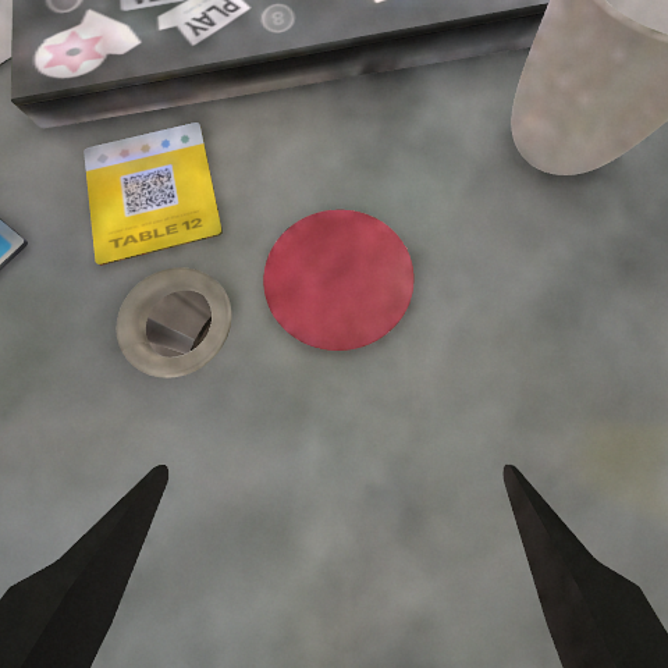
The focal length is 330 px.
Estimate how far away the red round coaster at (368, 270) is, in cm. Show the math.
Real size ≈ 9.2 cm
Opposite edges: (286, 331), (390, 228)
Apparent size = √((390 - 286)² + (331 - 228)²) = 146 px
Depth = focal length · real size / apparent size = 330 · 9.2 / 146 = 20.8 cm
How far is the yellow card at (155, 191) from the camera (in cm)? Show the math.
Real size ≈ 8.1 cm
Opposite edges: (89, 207), (211, 179)
Apparent size = √((211 - 89)² + (207 - 179)²) = 125 px
Depth = focal length · real size / apparent size = 330 · 8.1 / 125 = 21.4 cm
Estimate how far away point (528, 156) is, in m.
0.209
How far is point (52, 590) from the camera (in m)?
0.066
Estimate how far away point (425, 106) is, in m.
0.237
